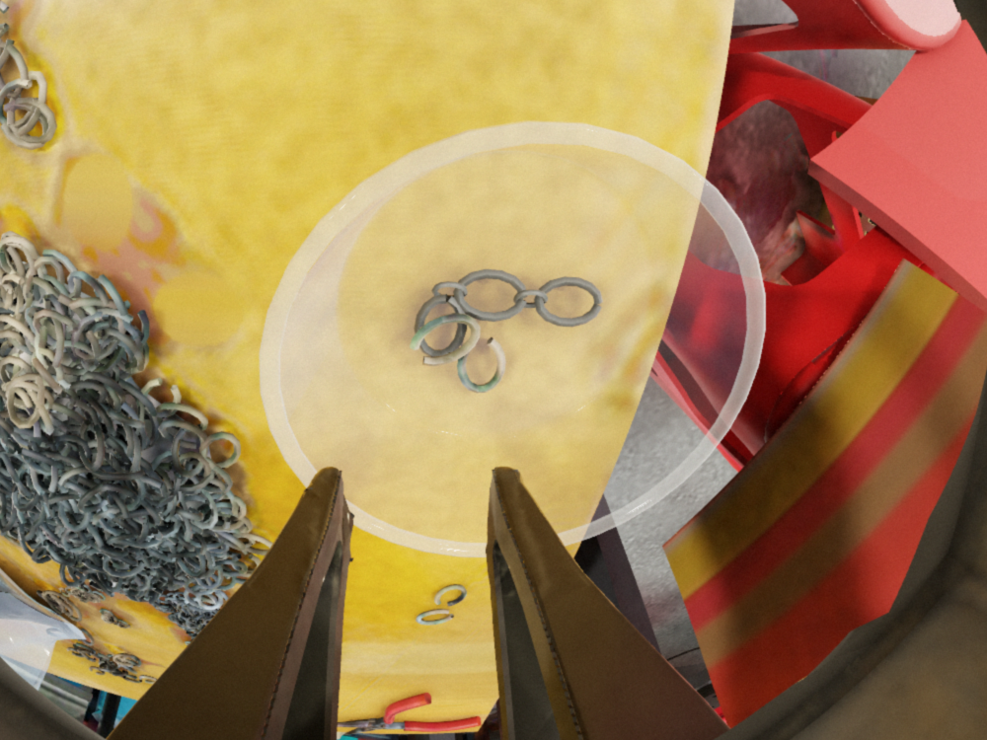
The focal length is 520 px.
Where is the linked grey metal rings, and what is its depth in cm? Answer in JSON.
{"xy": [503, 315], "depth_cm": 13.6}
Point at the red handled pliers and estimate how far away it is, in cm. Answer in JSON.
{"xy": [392, 708], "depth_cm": 29.0}
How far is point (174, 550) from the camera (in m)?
0.173
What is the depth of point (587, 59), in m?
0.112
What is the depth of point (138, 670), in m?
0.284
